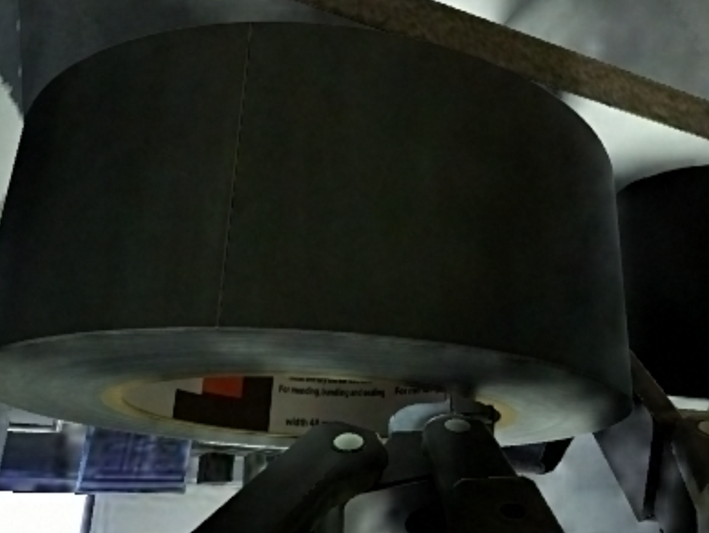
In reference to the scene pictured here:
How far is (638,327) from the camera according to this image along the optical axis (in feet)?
0.605

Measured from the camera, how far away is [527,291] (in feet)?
0.341

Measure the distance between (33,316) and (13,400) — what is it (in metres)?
0.053

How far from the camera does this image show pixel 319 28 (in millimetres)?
109

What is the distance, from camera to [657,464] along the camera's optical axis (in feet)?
0.421

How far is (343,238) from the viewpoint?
9.7 cm

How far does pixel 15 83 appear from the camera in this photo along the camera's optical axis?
167 mm

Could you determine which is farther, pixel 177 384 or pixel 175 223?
pixel 177 384

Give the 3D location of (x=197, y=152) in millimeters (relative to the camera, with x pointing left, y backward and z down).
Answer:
(22, -104, -16)

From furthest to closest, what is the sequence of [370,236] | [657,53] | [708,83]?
[657,53]
[708,83]
[370,236]

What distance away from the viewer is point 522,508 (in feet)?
0.299

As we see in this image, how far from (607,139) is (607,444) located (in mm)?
78

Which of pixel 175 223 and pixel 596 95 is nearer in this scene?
pixel 175 223

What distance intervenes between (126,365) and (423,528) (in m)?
0.054

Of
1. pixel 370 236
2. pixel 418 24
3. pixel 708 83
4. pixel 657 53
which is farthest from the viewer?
pixel 657 53

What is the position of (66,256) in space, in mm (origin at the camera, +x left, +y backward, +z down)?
(40, -106, -1)

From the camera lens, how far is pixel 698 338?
6.68 inches

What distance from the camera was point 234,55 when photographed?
0.108 m

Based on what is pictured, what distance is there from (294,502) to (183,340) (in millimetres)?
27

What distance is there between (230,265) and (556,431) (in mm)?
98

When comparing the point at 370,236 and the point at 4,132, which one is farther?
the point at 4,132

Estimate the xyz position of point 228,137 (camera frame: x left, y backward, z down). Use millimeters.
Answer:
(18, -103, -18)
